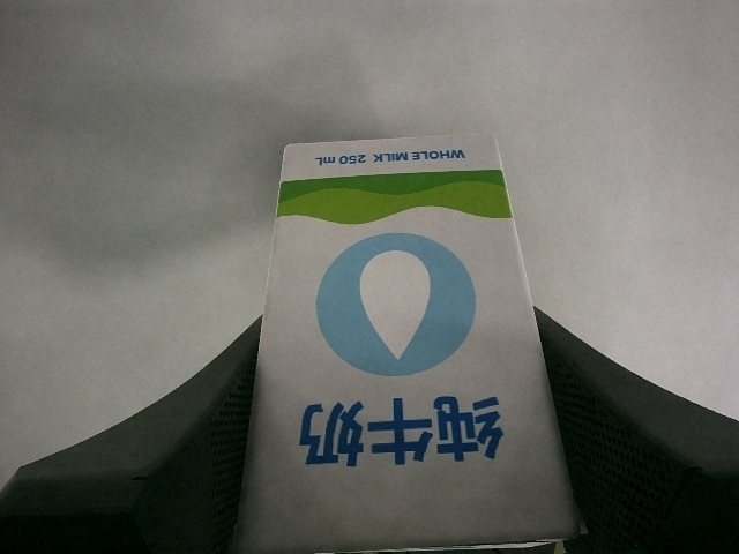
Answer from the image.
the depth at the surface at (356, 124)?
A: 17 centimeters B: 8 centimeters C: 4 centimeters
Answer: A: 17 centimeters
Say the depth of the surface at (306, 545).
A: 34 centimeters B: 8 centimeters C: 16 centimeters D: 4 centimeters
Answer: B: 8 centimeters
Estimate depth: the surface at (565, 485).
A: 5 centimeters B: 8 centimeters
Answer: B: 8 centimeters
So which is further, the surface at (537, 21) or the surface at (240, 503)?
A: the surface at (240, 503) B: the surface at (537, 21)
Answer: B: the surface at (537, 21)
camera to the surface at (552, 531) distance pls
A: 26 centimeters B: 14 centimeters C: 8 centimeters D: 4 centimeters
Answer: C: 8 centimeters
